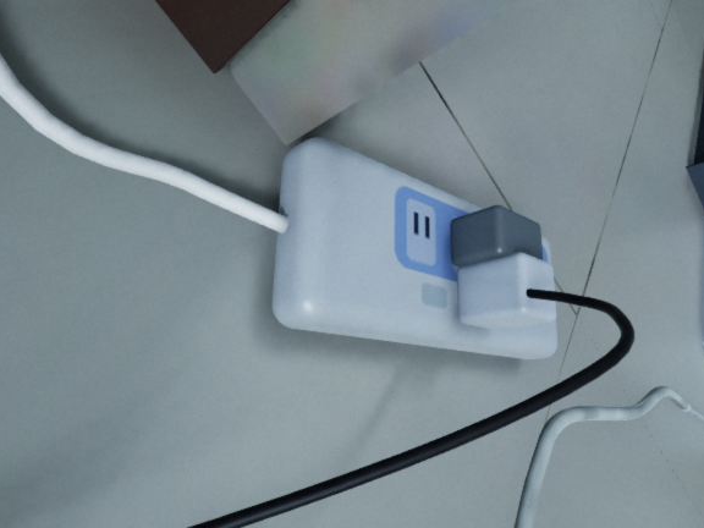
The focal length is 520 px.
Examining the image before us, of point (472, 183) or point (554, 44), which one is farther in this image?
point (554, 44)

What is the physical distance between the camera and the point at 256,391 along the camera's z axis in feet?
0.686

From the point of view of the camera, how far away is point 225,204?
20.5 centimetres

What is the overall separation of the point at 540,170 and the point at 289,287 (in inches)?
11.04

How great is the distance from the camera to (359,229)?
220 millimetres

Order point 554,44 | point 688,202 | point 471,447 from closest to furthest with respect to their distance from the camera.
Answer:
point 471,447 → point 554,44 → point 688,202

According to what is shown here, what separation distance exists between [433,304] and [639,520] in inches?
12.59

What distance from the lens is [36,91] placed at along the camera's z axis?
0.179m

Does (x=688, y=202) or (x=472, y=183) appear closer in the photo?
(x=472, y=183)

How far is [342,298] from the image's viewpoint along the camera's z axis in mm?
207

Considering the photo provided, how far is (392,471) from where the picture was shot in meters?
0.136

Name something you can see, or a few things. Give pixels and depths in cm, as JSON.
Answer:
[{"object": "white power strip", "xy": [402, 253], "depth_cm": 23.5}, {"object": "black cable", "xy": [626, 335], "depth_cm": 15.6}]

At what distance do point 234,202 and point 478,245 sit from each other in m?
0.114

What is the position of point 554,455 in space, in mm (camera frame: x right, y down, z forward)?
(137, 130, 342)

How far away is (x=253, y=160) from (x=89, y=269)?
3.22 inches

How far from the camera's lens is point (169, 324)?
19.2 centimetres

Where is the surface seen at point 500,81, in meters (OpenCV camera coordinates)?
(0.114, -0.140, 0.389)

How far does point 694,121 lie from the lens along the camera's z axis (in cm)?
78.6
